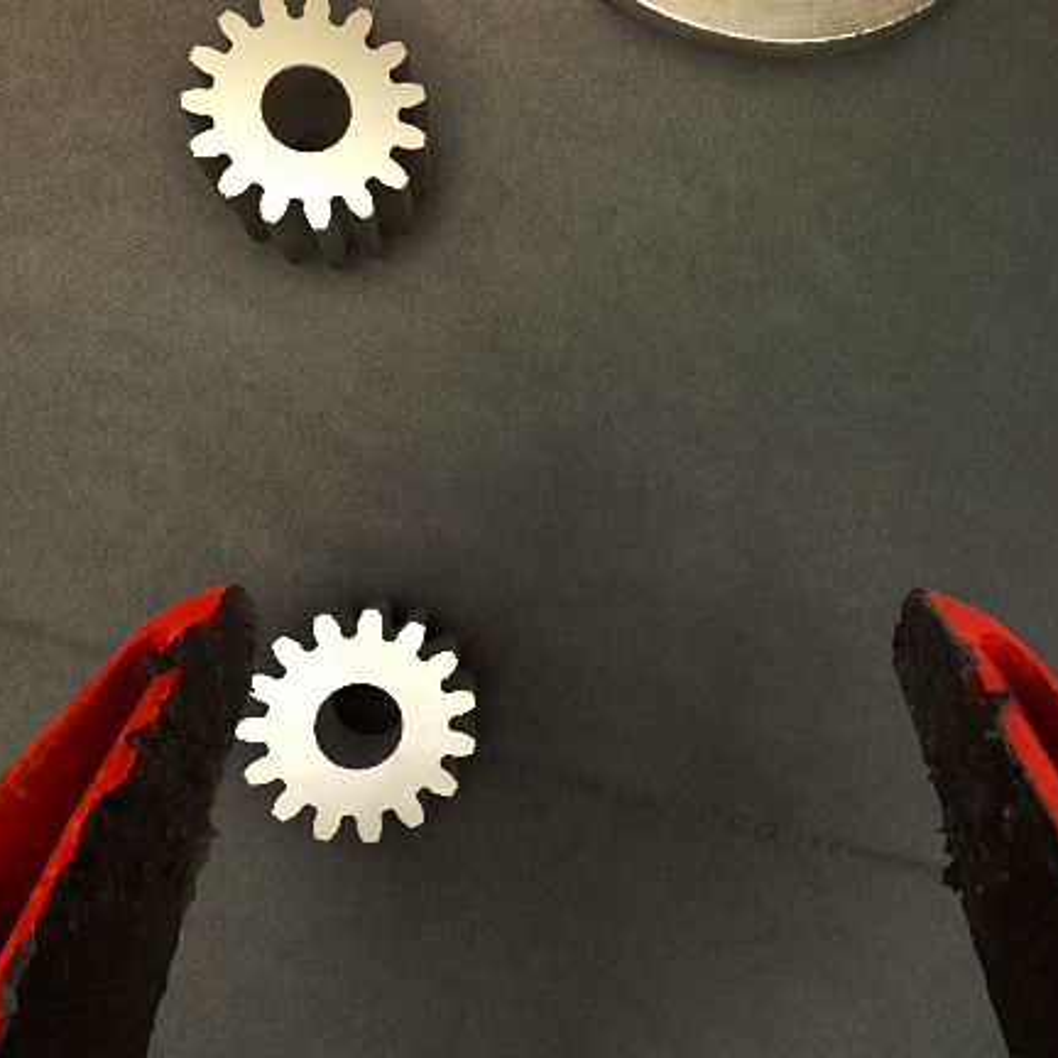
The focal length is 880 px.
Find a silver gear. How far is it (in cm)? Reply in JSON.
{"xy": [317, 753], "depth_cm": 15.5}
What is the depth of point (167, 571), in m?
0.17
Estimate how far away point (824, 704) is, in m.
0.20
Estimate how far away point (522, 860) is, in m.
0.19
